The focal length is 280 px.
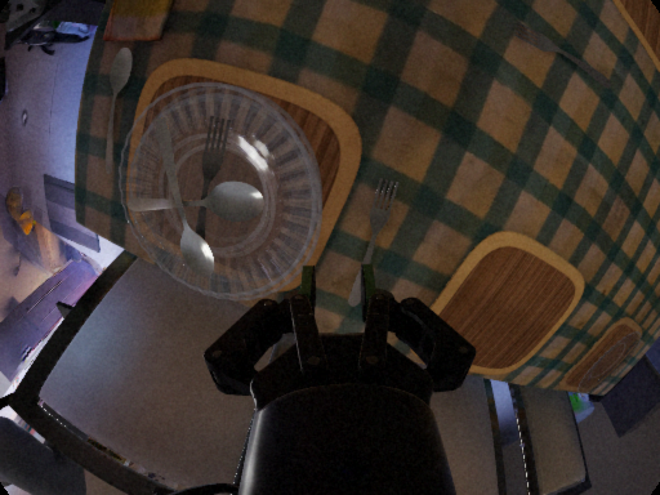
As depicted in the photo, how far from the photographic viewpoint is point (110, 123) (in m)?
0.254

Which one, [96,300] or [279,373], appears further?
[96,300]

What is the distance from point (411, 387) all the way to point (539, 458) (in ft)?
2.080

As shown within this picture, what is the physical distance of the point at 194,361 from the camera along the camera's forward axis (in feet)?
1.003

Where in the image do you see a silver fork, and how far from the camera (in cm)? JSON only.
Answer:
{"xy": [375, 214], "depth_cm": 30.0}

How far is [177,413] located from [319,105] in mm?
369

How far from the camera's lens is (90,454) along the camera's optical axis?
0.161 metres

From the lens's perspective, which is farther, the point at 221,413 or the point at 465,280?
the point at 465,280

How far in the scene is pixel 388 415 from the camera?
71 millimetres

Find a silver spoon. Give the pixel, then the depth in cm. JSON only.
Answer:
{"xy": [222, 203], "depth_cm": 24.7}

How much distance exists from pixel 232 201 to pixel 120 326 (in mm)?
240

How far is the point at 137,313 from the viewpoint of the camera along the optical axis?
311mm

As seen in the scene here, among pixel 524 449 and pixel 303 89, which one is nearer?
pixel 303 89

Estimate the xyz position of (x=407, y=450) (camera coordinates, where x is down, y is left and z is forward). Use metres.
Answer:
(0.056, -0.022, 0.061)

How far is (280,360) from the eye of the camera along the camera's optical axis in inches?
4.84

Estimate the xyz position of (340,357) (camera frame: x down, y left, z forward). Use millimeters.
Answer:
(52, -5, 125)

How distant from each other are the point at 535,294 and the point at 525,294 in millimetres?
22

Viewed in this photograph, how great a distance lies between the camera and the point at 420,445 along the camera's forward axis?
0.064 meters

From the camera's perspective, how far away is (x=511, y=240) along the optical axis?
0.300 metres
